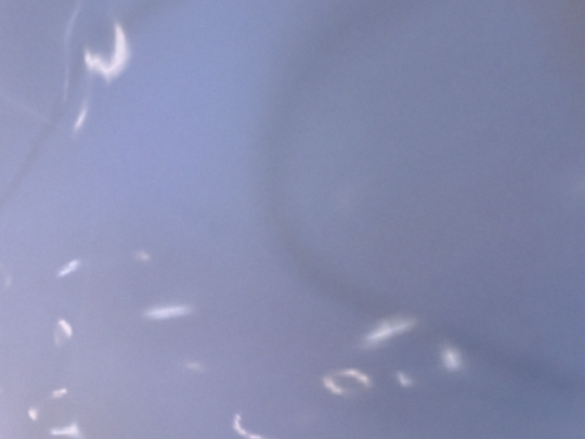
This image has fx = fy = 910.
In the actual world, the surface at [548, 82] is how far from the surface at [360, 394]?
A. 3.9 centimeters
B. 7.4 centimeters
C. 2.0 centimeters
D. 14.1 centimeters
A
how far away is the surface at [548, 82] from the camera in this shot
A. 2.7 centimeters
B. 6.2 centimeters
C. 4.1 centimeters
B
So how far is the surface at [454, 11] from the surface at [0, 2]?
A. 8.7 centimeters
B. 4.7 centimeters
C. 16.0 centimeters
A
